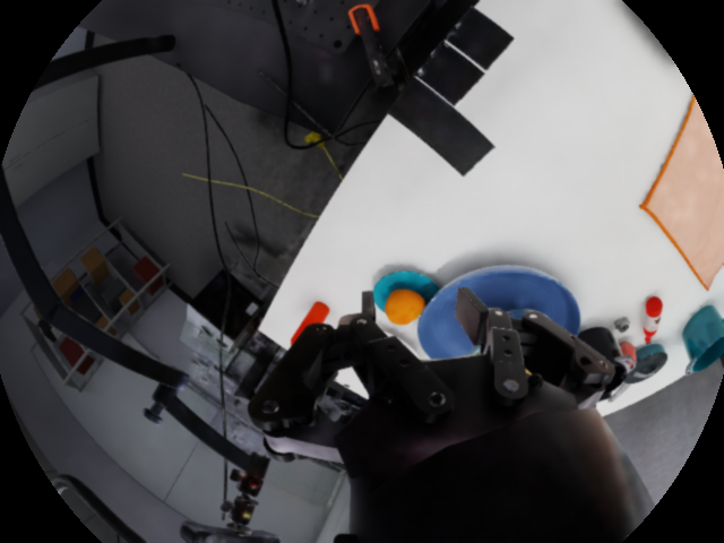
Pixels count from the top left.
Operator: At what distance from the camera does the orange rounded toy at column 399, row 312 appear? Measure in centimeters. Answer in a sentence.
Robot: That's 34.3 cm.
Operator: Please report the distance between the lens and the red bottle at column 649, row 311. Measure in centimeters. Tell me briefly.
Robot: Depth: 21.0 cm.
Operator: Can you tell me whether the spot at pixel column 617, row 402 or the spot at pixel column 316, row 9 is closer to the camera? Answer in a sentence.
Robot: I'd say the spot at pixel column 316, row 9.
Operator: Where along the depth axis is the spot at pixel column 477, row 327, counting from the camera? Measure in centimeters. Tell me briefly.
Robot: Maybe 12.7 cm.
